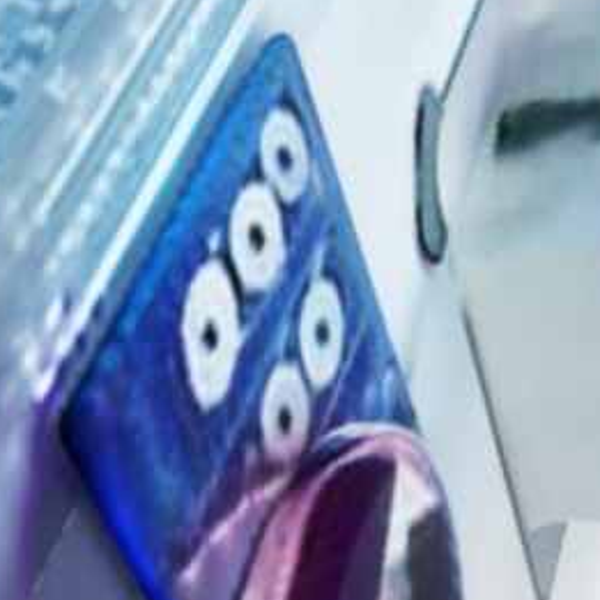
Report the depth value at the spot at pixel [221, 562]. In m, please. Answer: 0.252
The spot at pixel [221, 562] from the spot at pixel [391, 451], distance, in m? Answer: 0.047
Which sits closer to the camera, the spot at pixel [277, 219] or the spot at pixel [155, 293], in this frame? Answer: spot at pixel [155, 293]
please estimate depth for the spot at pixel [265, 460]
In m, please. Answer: 0.269
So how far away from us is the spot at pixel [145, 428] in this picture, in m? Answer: 0.229
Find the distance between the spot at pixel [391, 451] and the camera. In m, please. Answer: 0.283
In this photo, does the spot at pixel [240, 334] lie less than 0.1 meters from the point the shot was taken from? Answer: No
